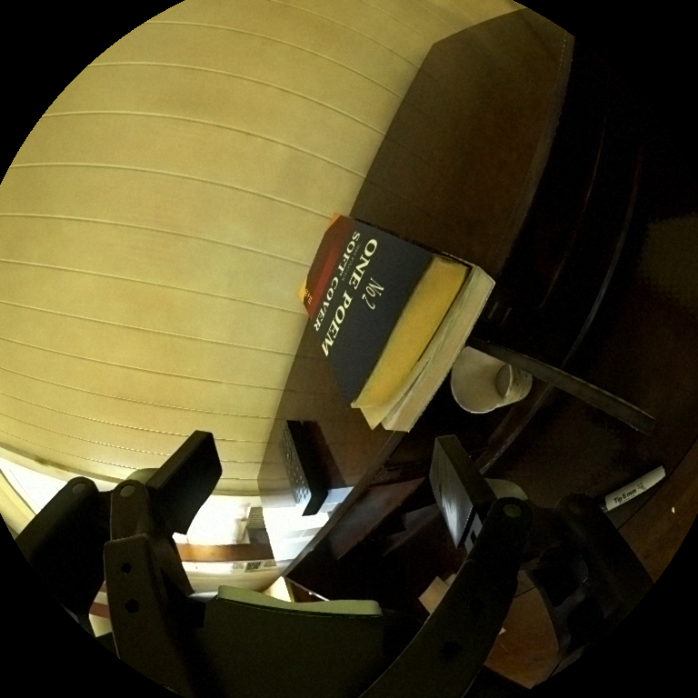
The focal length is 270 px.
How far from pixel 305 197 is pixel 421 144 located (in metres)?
0.19

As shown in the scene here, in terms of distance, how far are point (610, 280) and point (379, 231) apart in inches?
13.19

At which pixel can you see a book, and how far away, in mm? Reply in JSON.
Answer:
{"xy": [362, 288], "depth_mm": 180}

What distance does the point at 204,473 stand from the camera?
0.08 meters

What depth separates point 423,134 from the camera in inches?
8.87

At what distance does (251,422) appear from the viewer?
1.751 feet

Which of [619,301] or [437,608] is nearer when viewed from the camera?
[437,608]

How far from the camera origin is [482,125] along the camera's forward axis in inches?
6.06

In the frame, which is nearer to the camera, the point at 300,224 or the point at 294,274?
the point at 300,224

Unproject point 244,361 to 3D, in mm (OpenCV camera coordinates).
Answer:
(-187, 22, 454)

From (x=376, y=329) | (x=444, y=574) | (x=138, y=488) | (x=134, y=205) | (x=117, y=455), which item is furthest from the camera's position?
(x=117, y=455)

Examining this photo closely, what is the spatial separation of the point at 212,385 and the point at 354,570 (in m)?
0.51

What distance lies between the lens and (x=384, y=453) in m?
0.22

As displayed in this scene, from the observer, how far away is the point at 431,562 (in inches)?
15.45

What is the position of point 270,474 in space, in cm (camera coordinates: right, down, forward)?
(-16.5, 26.4, 49.8)

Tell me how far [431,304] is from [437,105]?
0.27 m

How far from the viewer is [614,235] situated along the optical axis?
211mm

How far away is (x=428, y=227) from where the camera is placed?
208 millimetres

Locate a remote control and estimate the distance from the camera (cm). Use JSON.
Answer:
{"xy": [304, 489], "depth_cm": 28.2}
